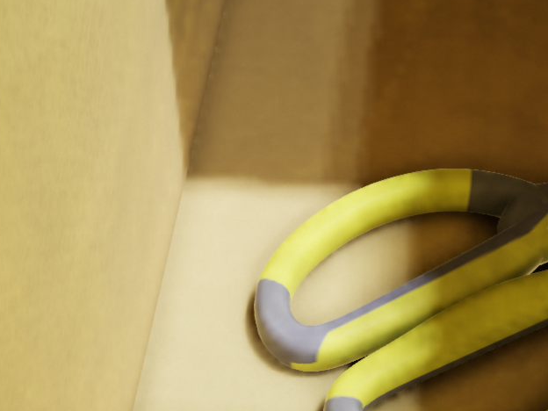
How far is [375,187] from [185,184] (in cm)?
5.6

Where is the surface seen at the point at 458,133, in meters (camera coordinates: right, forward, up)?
(0.054, 0.374, 0.021)

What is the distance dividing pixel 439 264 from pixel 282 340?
0.177 ft

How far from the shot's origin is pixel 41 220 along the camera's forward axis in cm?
22.0

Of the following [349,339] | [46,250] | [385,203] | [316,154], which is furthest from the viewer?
[316,154]

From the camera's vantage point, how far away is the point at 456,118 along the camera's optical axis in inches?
14.88

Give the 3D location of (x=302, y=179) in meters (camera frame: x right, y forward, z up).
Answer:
(0.008, 0.364, 0.007)

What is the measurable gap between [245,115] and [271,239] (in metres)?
0.048

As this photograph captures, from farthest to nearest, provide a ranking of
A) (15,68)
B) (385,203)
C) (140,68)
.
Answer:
(385,203)
(140,68)
(15,68)

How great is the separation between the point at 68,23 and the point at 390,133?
0.541ft

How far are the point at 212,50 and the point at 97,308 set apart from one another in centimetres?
14.4

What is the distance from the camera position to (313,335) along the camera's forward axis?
314 millimetres

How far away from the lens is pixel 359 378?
306 millimetres

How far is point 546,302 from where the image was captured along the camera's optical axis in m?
0.321

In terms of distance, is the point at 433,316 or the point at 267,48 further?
the point at 267,48

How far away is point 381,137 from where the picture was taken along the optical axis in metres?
0.374

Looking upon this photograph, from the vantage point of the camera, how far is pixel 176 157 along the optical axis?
1.140 feet

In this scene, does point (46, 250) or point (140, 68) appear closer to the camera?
point (46, 250)

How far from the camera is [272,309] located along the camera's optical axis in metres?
0.320

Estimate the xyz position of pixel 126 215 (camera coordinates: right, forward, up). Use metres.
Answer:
(-0.034, 0.288, -0.002)

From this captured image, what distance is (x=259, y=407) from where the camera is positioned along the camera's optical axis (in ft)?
1.035

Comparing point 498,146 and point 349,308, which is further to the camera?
point 498,146

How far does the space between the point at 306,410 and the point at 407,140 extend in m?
0.096
